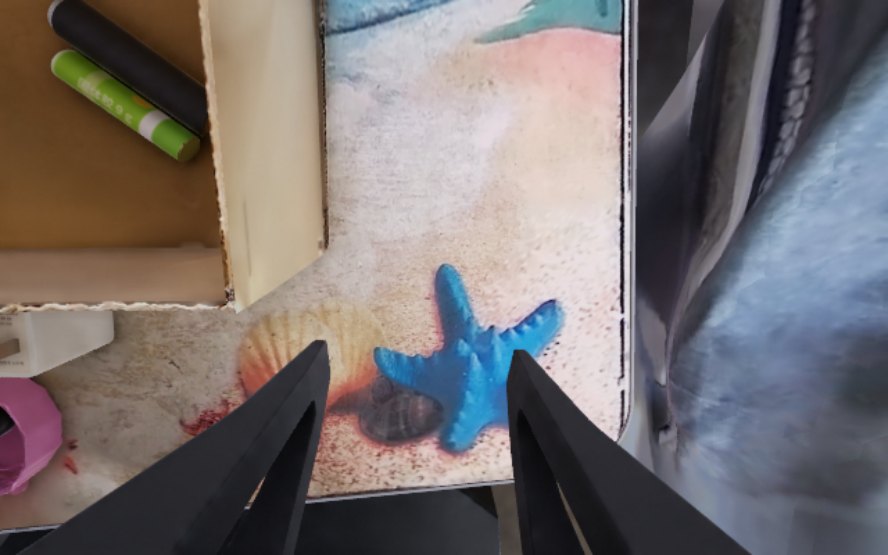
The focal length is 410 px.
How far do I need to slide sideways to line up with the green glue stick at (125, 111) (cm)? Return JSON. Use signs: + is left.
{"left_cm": 14.2}
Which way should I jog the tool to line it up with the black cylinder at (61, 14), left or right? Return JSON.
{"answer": "left"}
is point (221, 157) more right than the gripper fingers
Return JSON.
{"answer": false}
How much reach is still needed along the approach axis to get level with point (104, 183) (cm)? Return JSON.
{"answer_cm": 12.5}
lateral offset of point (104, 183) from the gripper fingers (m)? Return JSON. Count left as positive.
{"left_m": 0.168}
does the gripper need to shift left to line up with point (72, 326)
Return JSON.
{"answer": true}
